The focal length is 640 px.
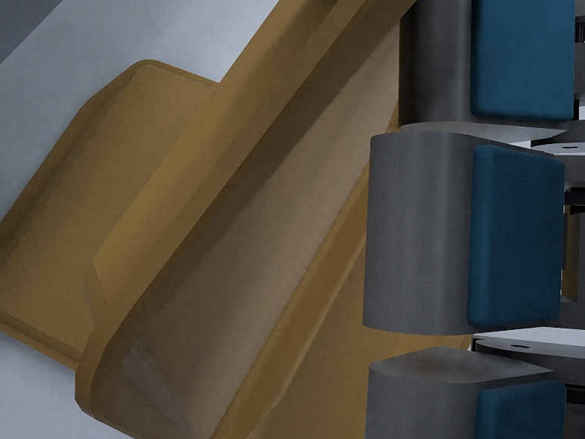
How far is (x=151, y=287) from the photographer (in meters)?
0.09

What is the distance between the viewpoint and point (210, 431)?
1.313 feet

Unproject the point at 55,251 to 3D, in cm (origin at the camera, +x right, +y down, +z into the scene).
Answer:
(-21.7, 3.0, 58.7)

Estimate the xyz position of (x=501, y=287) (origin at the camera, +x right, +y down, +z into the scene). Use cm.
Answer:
(2.5, 0.8, 7.8)

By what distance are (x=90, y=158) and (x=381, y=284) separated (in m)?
0.59

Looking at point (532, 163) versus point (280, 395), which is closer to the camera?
point (532, 163)

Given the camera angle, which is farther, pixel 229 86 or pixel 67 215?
pixel 67 215

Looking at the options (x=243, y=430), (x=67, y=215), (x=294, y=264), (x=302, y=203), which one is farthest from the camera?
(x=67, y=215)

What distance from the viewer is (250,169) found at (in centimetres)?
8.3

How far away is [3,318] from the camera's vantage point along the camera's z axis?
57.3cm

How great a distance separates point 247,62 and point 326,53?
42mm

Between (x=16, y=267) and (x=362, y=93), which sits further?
(x=16, y=267)

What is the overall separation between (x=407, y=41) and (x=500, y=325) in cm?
4.8

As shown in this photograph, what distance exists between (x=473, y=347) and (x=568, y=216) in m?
0.03

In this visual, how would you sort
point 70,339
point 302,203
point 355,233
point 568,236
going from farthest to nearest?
point 70,339 → point 355,233 → point 302,203 → point 568,236

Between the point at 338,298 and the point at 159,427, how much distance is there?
15.58 inches

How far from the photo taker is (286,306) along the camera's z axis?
461 mm

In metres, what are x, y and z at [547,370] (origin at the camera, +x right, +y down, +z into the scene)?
(0.035, 0.021, 0.088)

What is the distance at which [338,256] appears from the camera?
0.50 m

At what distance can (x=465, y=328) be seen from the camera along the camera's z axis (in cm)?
7.8

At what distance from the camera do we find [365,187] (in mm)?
513

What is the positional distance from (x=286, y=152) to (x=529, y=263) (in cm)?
3.5

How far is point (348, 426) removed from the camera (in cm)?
50.1
